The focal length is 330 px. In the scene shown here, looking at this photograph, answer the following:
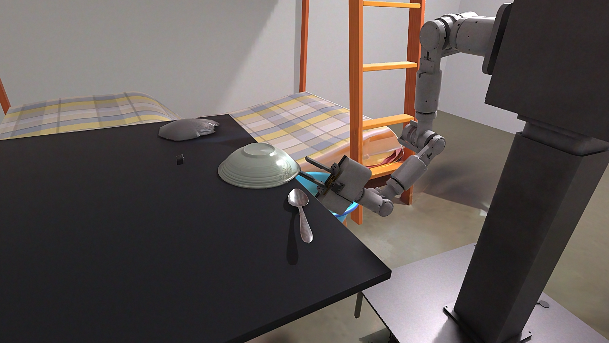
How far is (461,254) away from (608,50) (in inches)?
34.29

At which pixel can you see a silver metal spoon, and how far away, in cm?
(293, 198), 71.4 cm

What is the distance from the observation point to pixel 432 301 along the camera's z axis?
1.042 meters

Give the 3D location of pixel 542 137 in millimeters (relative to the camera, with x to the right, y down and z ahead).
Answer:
(506, -72, 696)

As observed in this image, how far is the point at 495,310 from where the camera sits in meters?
0.859

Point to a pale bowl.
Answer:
(248, 161)

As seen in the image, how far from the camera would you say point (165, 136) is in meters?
0.999

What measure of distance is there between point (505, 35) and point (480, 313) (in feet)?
2.348

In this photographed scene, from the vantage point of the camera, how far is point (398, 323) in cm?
96.5

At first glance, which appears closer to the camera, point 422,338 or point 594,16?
point 594,16

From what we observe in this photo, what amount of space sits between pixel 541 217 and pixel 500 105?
26.2cm

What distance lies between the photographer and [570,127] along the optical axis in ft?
2.045

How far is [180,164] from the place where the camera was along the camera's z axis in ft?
2.779

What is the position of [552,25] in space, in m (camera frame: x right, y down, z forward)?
(0.473, -0.278, 0.625)

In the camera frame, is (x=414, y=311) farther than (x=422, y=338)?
Yes

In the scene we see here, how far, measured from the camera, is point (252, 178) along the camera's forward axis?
0.760 m

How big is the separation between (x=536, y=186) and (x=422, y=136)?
408 mm

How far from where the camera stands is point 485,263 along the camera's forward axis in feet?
2.841
